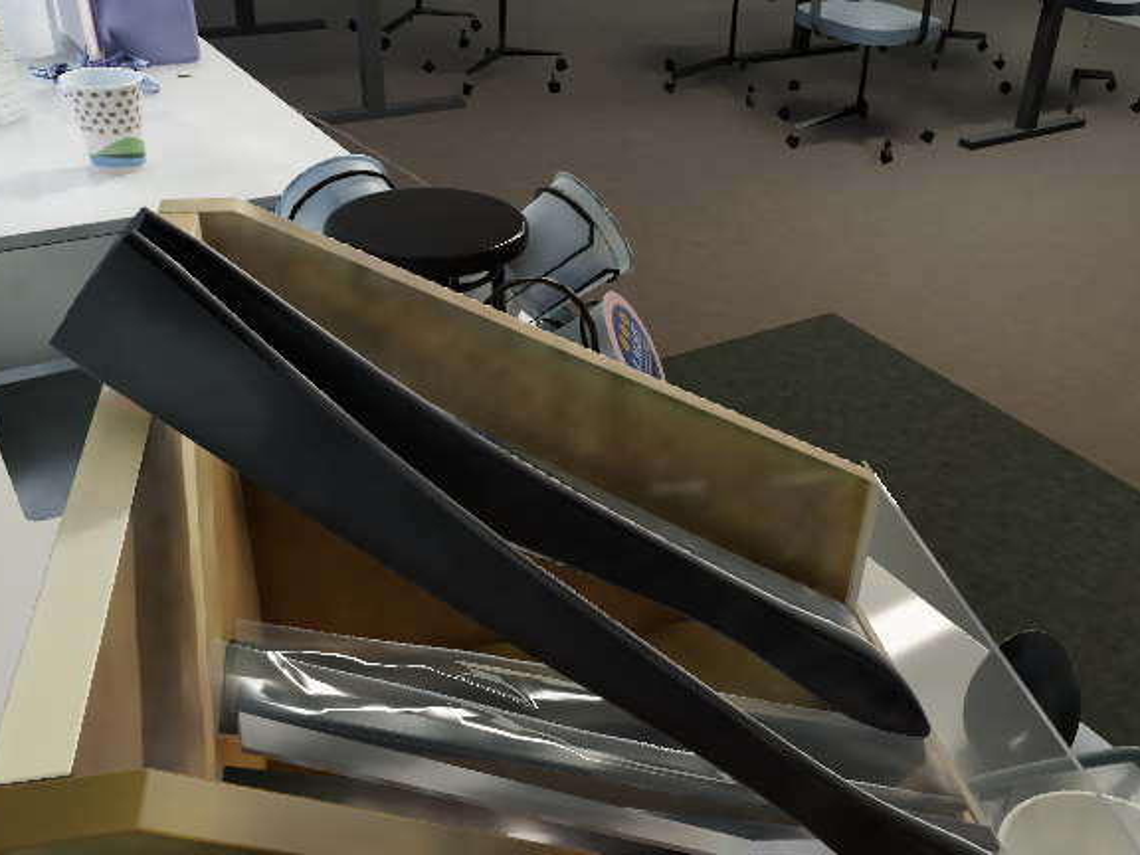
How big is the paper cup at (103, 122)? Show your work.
Physical size: about 12.7 cm
Edge pixels: (100, 67), (106, 173)
Apparent size = sqrt((106 - 100)^2 + (173 - 67)^2) = 106 px
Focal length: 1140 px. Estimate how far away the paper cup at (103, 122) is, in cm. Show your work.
Distance from the camera = focal length * physical size / apparent size = 1140 * 12.7 / 106 = 136.6 cm
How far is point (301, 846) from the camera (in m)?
0.118
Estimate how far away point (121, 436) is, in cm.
16.6
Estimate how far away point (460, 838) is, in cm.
13.1
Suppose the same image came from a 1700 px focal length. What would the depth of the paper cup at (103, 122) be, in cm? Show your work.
Distance from the camera = focal length * physical size / apparent size = 1700 * 12.7 / 106 = 203.7 cm
